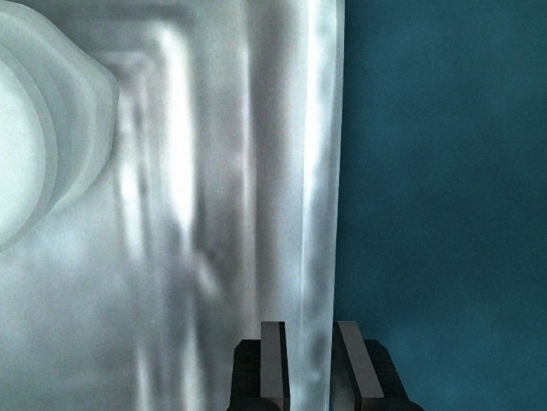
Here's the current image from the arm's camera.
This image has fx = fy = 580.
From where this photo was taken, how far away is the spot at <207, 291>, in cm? 17.4
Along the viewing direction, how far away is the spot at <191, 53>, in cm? 15.3
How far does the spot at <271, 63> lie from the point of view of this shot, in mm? 151
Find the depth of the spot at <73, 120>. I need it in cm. 12.9
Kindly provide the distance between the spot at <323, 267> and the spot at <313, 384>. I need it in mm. 36
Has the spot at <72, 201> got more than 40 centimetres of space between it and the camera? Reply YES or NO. NO.
